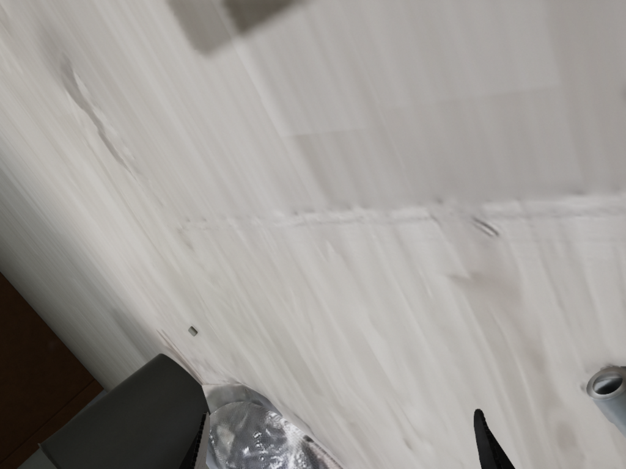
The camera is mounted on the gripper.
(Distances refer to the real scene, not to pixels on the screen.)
d(point (623, 380), point (133, 413)): 36 inches
point (198, 455) camera depth: 4 inches
depth order point (133, 413) vs point (623, 380) - farther: point (133, 413)
estimated 3D distance, point (2, 246) to point (119, 386): 38 inches
more distant of point (119, 386) / point (2, 246): point (2, 246)
